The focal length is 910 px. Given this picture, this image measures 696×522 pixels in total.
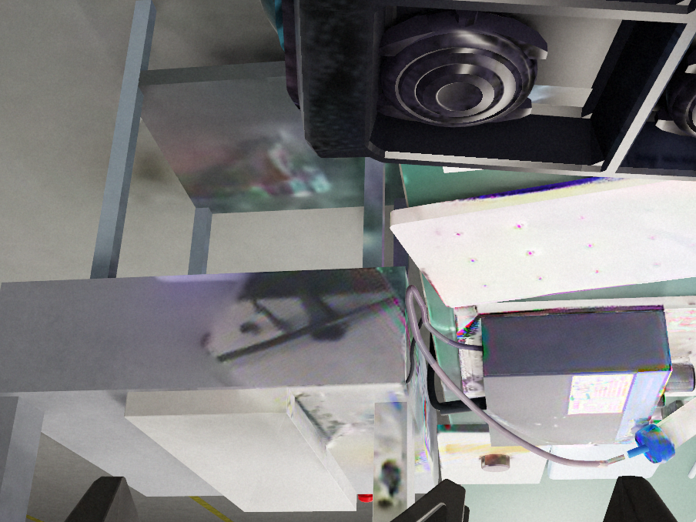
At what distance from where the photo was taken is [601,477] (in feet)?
4.368

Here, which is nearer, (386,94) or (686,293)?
(386,94)

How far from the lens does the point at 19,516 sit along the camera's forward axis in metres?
1.054

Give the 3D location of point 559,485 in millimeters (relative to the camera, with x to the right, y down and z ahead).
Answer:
(340, 361, 1454)

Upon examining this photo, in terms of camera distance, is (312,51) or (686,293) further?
(686,293)

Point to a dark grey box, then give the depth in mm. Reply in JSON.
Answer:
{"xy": [586, 356], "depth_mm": 782}

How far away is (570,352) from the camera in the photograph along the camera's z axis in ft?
2.581

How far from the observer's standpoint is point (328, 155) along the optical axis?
9.73 inches

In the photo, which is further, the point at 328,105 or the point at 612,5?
the point at 328,105

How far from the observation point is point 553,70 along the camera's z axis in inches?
9.40

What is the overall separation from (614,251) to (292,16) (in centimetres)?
51.9

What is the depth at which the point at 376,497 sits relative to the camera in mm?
1004

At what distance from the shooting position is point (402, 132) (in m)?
0.249

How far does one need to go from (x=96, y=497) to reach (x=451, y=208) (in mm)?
560

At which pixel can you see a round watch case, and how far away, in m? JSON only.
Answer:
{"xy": [481, 51], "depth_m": 0.218}

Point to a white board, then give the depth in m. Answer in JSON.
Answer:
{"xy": [606, 244], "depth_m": 0.682}

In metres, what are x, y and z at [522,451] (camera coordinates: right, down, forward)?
(0.236, 0.258, 1.227)

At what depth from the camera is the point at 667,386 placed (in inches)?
33.99

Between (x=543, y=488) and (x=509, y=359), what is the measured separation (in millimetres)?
762

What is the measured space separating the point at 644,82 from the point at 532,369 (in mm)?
590

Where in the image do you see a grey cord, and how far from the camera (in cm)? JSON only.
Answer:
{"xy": [550, 456], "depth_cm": 89.0}
